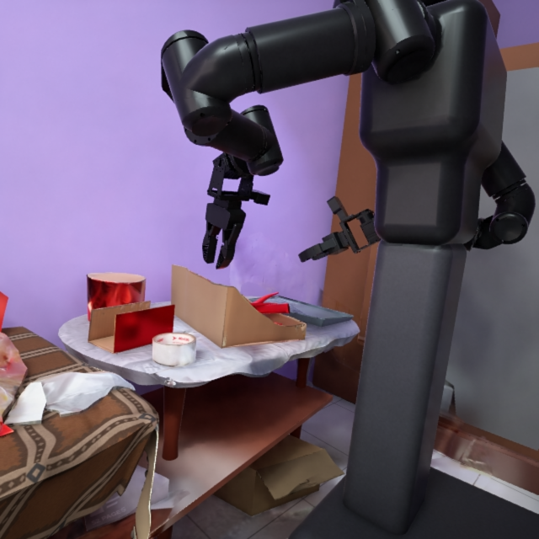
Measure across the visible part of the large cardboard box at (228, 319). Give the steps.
Physical size ~ 13.2 cm
Edge pixels: (216, 344), (242, 294)
Size in the image = sqrt((242 - 216)**2 + (344 - 294)**2) = 56 px
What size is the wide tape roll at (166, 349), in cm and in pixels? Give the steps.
Physical size ~ 8.4 cm
Edge pixels: (152, 349), (196, 349)
Size in the image = 196 - 152 = 44 px
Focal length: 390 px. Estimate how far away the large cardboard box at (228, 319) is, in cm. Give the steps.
Depth = focal length * physical size / size in the image = 390 * 13.2 / 56 = 91.9 cm
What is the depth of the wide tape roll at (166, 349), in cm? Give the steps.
Depth = focal length * physical size / size in the image = 390 * 8.4 / 44 = 74.5 cm
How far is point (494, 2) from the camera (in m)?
1.789
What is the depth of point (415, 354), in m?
0.724
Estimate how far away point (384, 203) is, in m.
0.719
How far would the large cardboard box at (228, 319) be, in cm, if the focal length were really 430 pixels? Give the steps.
Depth = focal length * physical size / size in the image = 430 * 13.2 / 56 = 101.4 cm
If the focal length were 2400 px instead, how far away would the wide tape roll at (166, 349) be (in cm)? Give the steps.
Depth = focal length * physical size / size in the image = 2400 * 8.4 / 44 = 458.2 cm
